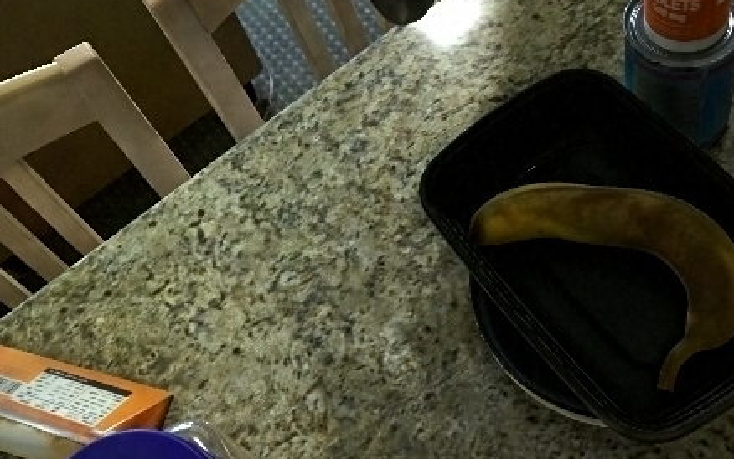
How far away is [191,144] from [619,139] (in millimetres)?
1526

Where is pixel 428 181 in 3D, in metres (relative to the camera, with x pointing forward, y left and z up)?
(0.579, -0.038, 0.030)

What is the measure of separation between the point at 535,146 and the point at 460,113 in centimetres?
12.4

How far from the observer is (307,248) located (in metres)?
0.702

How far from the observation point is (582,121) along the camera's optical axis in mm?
612

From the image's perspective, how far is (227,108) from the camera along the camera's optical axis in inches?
33.87

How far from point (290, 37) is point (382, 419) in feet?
5.186

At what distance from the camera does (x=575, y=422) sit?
23.52 inches

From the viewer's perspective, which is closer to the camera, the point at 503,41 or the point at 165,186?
the point at 503,41

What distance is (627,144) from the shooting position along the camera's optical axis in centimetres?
59.0

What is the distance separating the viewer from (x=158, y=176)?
85.4 cm

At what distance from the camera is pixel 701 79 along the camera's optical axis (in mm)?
578

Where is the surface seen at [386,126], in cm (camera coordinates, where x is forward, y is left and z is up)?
(73.7, -1.5, 8.3)

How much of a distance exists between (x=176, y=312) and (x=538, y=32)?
364 millimetres

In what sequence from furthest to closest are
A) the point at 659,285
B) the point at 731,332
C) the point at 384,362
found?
the point at 384,362, the point at 659,285, the point at 731,332

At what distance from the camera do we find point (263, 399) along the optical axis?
0.654 m

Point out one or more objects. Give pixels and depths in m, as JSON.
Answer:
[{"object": "wooden chair", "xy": [61, 92], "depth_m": 0.758}, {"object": "orange package", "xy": [74, 416], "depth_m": 0.640}]

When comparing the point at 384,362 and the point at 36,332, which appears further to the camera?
the point at 36,332
